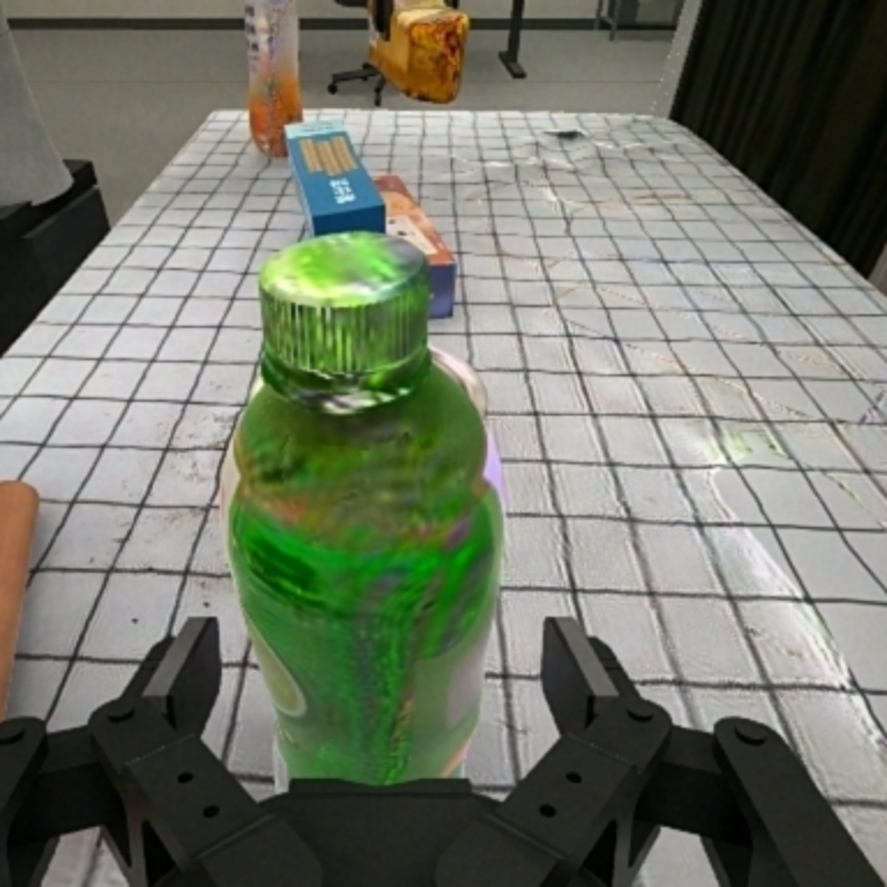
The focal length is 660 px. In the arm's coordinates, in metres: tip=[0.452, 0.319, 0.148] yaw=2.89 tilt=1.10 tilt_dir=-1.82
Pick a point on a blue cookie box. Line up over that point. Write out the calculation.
Blue cookie box: pixel (317, 183)
Going straight down, the gripper lands at: (380, 796)
Error right in the image: about -0.051 m
Error up in the image: about 0.394 m
Image right, in the arm's axes = (cos(yaw), sin(yaw)) = (cos(2.89), sin(2.89)) = (-0.969, 0.249)
Image up, in the arm's axes = (-sin(yaw), cos(yaw)) = (-0.249, -0.969)
Move = error right * image right + error up * image up = -0.051 * (-0.969, 0.249) + 0.394 * (-0.249, -0.969) = (-0.049, -0.394) m
New position = tip + move = (0.452, 0.319) + (-0.049, -0.394) = (0.403, -0.075) m
Length of the move = sqrt((-0.049)^2 + (-0.394)^2) = 0.397 m
Lined up before moving (within 0.02 m)? 0.397 >= 0.02, so no
